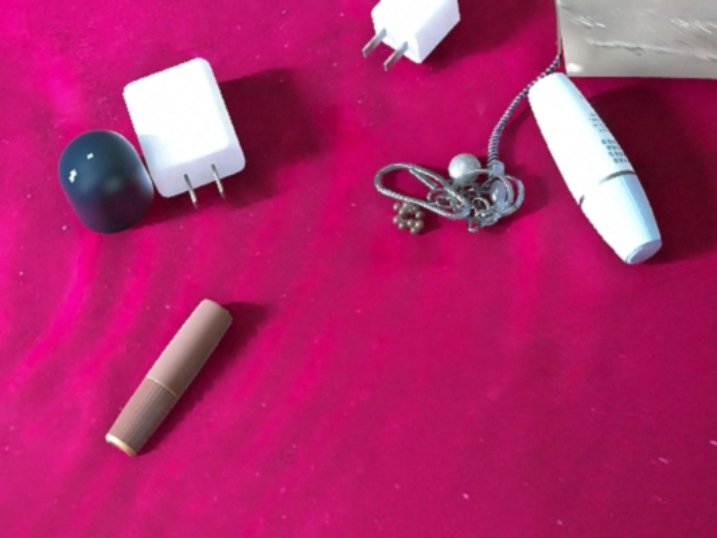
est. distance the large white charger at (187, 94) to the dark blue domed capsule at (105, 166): 54 millimetres
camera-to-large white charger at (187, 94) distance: 780 millimetres
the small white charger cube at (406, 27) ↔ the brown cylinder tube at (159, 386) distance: 194 millimetres
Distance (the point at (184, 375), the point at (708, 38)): 263 millimetres
